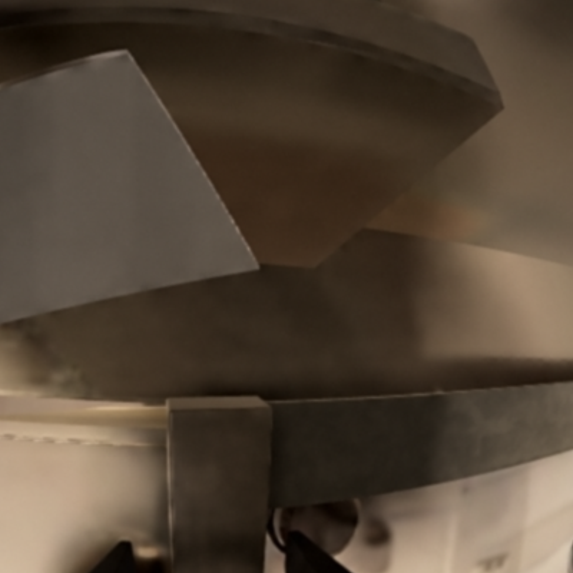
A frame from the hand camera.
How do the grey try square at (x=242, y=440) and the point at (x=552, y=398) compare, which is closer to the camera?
The grey try square at (x=242, y=440)
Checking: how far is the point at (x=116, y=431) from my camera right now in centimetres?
About 11.4 cm
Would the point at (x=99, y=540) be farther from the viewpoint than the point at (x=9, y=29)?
Yes
